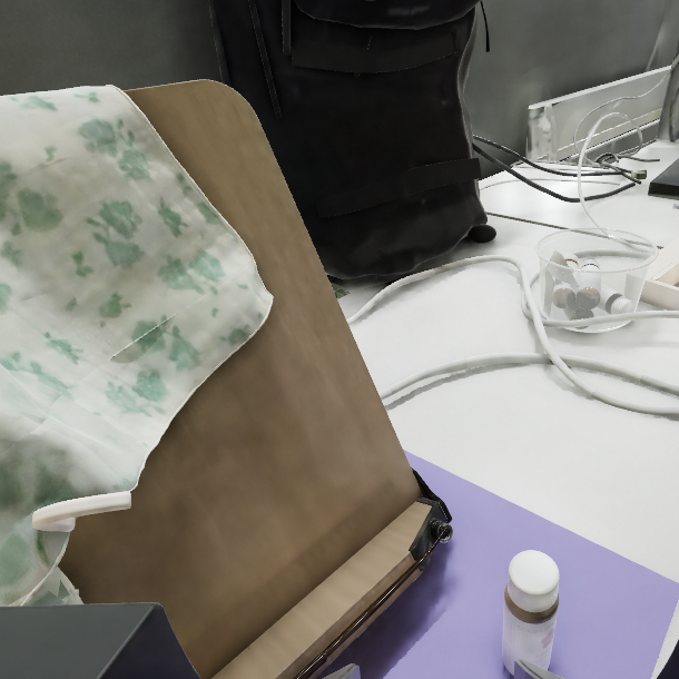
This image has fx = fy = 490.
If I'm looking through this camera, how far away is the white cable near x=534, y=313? 45.7 cm.
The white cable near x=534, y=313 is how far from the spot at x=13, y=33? 54.0 cm.
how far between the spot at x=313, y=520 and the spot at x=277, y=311 11.1 cm.
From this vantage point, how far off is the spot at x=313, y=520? 26.0 cm.
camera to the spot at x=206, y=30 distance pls 62.3 cm.
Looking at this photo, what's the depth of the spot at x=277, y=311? 25.5 cm.
